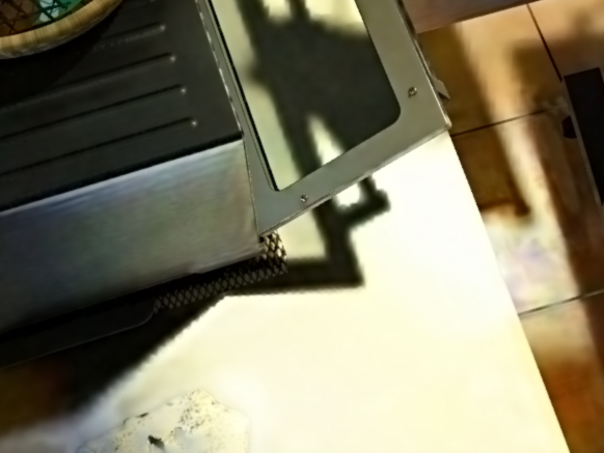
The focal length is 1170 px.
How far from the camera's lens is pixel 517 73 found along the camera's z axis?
2196 mm

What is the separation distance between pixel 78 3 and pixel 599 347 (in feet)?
4.456

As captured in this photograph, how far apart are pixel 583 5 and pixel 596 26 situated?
0.051 m

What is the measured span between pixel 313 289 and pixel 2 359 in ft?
0.921

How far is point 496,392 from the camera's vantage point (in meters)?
1.015

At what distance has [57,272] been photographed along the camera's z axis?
931 millimetres

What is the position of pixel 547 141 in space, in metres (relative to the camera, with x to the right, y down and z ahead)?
(0.448, -0.156, 2.140)

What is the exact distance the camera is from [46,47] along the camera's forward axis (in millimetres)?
823

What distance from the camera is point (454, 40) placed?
7.305 ft

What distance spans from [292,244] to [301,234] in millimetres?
12

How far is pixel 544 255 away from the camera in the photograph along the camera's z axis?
6.739 ft

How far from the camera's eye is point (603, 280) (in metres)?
2.034

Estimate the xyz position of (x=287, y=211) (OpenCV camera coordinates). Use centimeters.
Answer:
(-1.2, -1.2, 98.6)

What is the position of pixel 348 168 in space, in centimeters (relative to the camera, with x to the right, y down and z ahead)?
(3.8, -4.8, 96.2)

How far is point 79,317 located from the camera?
3.406ft

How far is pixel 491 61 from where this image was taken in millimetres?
2207

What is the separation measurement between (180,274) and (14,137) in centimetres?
23.6
